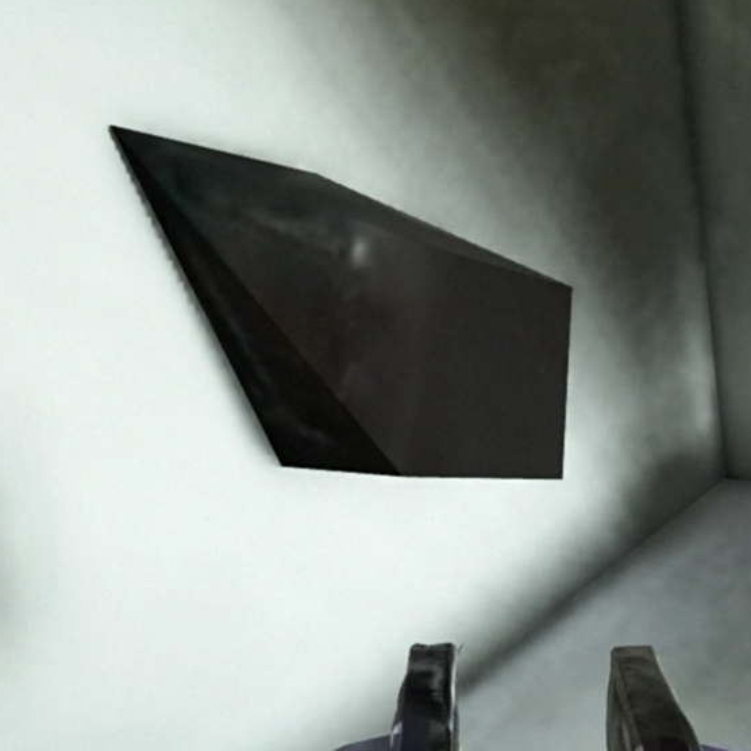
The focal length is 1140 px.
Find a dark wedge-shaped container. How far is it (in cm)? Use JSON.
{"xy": [450, 369], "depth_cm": 31.0}
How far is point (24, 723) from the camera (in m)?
0.254
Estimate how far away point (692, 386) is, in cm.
53.9
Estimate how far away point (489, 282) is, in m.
0.326
